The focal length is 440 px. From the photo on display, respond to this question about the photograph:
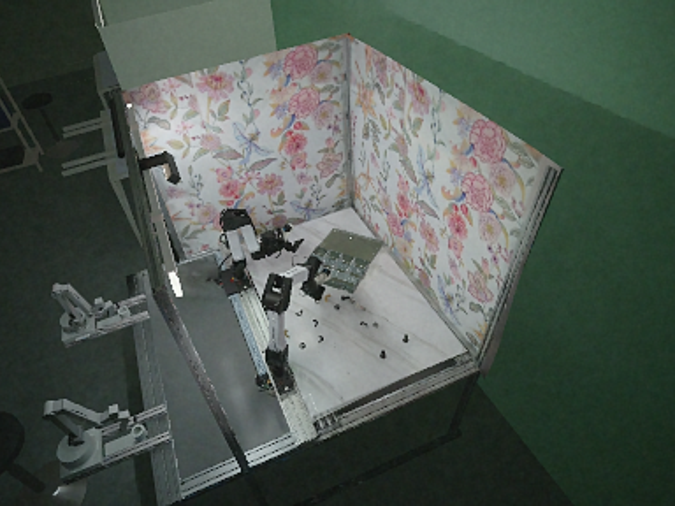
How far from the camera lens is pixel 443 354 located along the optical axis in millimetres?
1892

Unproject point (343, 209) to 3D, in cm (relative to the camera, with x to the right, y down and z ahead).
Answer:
(3.5, -25.2, 261.8)

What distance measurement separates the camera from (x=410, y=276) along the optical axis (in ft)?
7.361

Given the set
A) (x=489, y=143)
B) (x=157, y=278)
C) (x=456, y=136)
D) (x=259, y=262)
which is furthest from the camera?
(x=259, y=262)

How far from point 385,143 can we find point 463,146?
0.560 metres

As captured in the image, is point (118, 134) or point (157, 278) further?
point (118, 134)

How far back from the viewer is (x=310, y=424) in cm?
169.3

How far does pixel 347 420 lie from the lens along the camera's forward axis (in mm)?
1739

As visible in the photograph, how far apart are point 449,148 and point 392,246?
0.814 meters

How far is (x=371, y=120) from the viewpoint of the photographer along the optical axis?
2.103 meters

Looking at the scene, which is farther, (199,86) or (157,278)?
(199,86)

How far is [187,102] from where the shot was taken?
1.907 meters

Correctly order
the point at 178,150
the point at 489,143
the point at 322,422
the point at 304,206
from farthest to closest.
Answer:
the point at 304,206 > the point at 178,150 > the point at 322,422 > the point at 489,143

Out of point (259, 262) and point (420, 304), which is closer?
point (420, 304)

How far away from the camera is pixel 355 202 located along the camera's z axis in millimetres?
2639

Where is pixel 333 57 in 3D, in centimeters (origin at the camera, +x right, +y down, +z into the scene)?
(-2.1, -90.8, 207.0)

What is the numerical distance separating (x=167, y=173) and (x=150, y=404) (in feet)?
3.273

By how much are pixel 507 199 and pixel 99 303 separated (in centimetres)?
170.9

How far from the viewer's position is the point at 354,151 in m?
2.407

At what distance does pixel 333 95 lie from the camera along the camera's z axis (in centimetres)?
219.0

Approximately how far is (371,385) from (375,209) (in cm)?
99.4

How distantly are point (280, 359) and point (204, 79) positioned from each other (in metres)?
1.228

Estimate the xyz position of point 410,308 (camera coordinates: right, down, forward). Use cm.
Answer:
(33.0, 25.3, 207.3)
